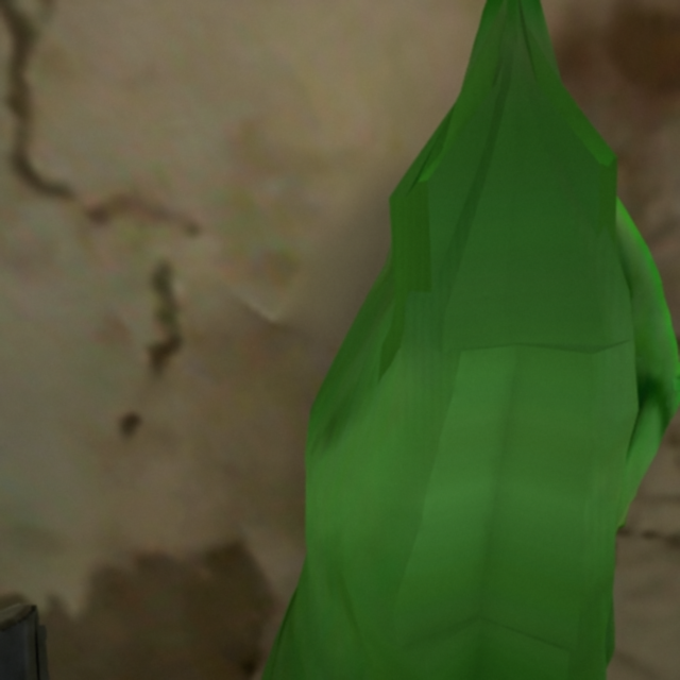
> Given 130 millimetres, is the green cloth at (x=519, y=392) nearer the camera than that? Yes or no?
Yes
> what is distance of the spot at pixel (x=498, y=183) to the camera
Answer in millimetres.
77 millimetres
> I want to know how far the spot at pixel (x=539, y=107) is from the camera. Answer in millimetres.
75 millimetres
> Range to the spot at pixel (x=352, y=541) (millimetres)?
94 millimetres
> Estimate how far from the lens the spot at pixel (x=492, y=129) is. Answer in millimetres.
76 millimetres
> Please determine how far apart the spot at pixel (x=352, y=541) and the green cloth at (x=519, y=392) are. Answer in millimetres.
34 millimetres
> How far does the spot at pixel (x=585, y=452) lie from the point of view of this shot (millimetres)?
82 millimetres
> Depth reading at the spot at pixel (x=536, y=383) (millimetres)?
83 millimetres
